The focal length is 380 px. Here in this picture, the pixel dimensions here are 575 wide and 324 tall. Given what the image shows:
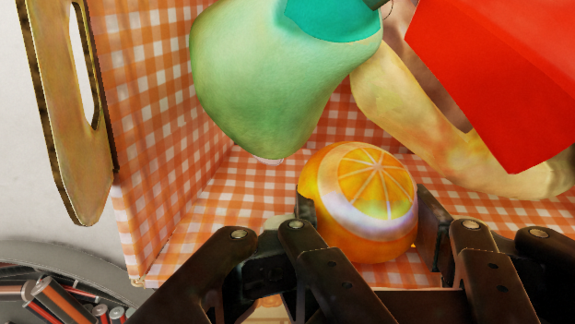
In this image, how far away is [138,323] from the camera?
8.2 centimetres

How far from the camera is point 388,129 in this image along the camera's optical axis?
6.64 inches

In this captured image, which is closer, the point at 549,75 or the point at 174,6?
the point at 549,75

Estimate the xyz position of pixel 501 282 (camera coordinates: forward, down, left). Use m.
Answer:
(0.089, 0.028, -0.050)

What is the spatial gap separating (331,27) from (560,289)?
108mm

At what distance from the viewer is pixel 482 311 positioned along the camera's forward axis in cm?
8.1

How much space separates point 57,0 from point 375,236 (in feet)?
0.397

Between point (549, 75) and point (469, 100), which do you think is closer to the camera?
point (549, 75)

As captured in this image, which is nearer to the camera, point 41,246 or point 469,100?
point 469,100

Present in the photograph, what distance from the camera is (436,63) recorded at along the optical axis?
139 mm

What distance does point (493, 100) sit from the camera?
12.6 cm

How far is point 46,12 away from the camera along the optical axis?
0.078 metres

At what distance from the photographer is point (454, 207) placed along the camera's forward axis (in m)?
0.189

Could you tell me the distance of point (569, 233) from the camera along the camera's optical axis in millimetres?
179

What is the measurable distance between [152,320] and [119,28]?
0.280 feet

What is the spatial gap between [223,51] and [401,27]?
0.080 metres

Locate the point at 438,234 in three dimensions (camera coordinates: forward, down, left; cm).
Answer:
(13.4, 2.5, -5.3)
